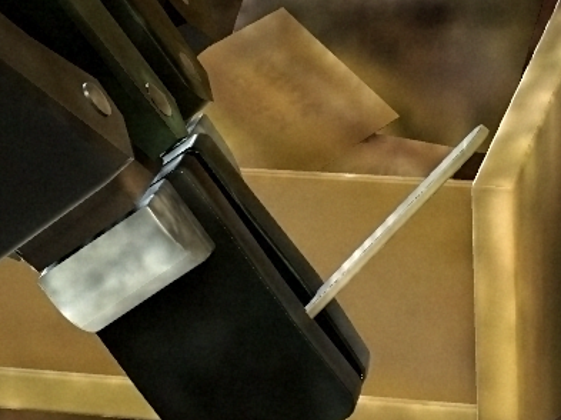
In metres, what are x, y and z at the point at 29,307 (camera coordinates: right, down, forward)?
(-0.050, 0.020, 0.698)

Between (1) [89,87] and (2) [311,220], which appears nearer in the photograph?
(1) [89,87]

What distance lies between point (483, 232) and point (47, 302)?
9.5 cm

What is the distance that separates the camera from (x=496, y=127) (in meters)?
0.70

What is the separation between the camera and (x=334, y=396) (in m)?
0.42

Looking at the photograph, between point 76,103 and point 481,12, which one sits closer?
point 76,103

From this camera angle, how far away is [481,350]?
0.66 m

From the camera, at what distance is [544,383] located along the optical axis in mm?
674

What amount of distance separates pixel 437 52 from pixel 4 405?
113 millimetres

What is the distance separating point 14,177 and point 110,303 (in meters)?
0.03

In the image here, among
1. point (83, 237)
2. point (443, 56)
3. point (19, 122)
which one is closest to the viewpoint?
point (19, 122)

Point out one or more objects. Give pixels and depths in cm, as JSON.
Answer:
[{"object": "wooden stirrer", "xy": [476, 135], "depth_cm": 41.9}]

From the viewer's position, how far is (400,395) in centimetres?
67.1

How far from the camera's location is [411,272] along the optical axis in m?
0.66

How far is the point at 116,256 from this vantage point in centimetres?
41.0

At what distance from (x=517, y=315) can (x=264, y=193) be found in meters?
0.06

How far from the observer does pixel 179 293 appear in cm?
42.3

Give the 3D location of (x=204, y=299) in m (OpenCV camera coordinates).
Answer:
(-0.009, 0.011, 0.422)
